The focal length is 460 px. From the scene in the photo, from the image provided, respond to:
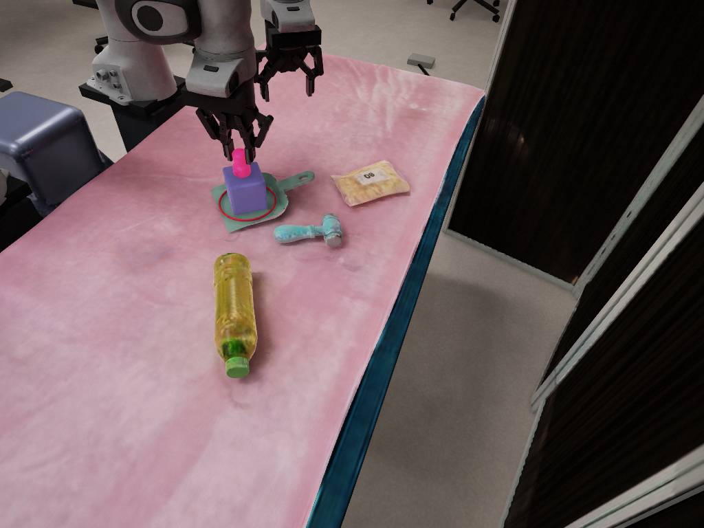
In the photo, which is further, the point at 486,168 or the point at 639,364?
the point at 486,168

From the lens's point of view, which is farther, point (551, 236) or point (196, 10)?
point (551, 236)

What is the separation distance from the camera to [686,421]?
53.7 cm

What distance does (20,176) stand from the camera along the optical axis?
1.01 meters

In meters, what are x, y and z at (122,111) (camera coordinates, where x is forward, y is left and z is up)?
(1.165, 0.587, 0.390)

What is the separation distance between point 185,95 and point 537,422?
123.6 centimetres

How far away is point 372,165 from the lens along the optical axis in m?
1.03

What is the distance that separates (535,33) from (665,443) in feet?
3.89

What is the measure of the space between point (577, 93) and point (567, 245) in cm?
56.3

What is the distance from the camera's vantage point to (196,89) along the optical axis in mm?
663

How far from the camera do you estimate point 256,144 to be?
2.651 ft

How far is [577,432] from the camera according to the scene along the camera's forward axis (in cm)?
91.7

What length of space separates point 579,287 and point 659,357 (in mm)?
1127

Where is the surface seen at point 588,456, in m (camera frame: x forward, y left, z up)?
(0.792, -0.411, -0.335)

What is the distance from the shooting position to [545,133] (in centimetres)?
148.6

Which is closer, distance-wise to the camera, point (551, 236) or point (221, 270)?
point (221, 270)

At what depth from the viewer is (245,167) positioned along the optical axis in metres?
0.86
